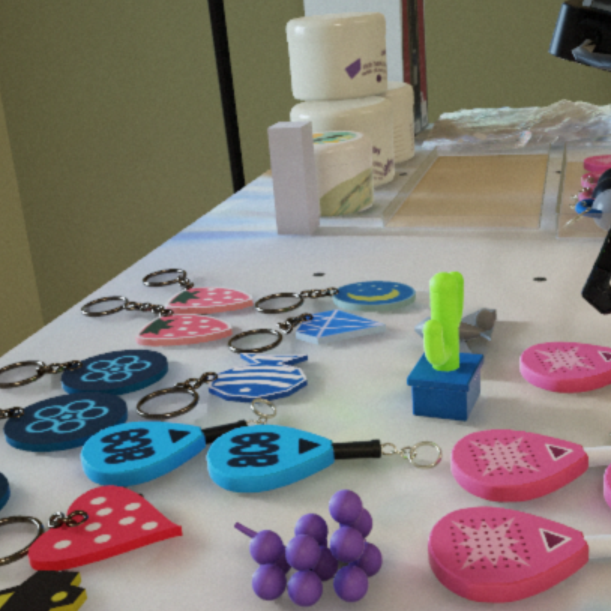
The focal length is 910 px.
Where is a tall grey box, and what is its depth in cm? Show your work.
Position in the image: (290, 165)
Edge pixels: (289, 121), (298, 234)
Size in the image = √((298 - 289)² + (234 - 121)²) = 113 px
Physical size ≈ 8.2 cm
Distance = focal length · physical size / size in the image = 910 · 8.2 / 113 = 66.0 cm
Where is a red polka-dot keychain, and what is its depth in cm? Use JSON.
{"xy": [89, 517], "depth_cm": 33.6}
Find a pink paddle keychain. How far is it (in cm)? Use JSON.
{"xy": [575, 364], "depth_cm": 41.8}
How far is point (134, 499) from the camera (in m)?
0.345
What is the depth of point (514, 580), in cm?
27.8
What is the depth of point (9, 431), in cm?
40.7
